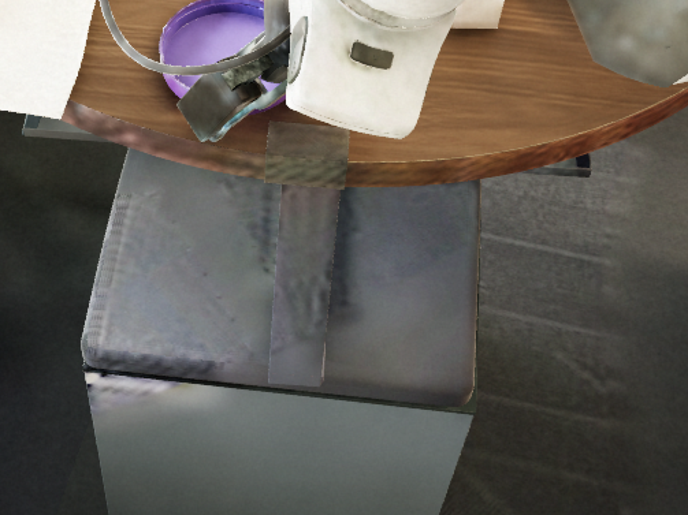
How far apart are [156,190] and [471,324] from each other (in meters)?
0.349

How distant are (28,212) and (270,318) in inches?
35.61

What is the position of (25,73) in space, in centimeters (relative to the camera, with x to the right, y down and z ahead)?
(-20.5, -11.9, 79.7)

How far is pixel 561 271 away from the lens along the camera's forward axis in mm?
2022

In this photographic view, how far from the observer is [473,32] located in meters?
0.856

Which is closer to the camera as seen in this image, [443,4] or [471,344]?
[443,4]

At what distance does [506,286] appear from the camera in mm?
1994

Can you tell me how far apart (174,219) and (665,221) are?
43.12 inches

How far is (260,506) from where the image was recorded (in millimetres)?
1418

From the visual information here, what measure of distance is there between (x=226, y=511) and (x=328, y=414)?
27.6cm

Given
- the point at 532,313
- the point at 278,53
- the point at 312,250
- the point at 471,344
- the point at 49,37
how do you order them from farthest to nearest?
the point at 532,313
the point at 471,344
the point at 312,250
the point at 49,37
the point at 278,53

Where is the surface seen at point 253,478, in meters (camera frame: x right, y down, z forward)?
(-0.098, 0.242, 1.363)

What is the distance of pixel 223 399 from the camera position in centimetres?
122.5

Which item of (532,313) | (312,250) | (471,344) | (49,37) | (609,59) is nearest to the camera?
(609,59)

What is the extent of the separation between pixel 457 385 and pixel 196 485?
1.193 feet

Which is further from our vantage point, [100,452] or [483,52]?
[100,452]

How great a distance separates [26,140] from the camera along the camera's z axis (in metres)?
2.075

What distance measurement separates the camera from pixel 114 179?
80.47 inches

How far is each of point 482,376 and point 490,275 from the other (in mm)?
189

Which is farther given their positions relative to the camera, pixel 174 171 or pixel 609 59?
pixel 174 171

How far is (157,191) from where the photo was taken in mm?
1283

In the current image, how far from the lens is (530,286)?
6.557 ft

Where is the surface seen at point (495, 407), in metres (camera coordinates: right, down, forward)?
(0.224, 0.223, 1.862)
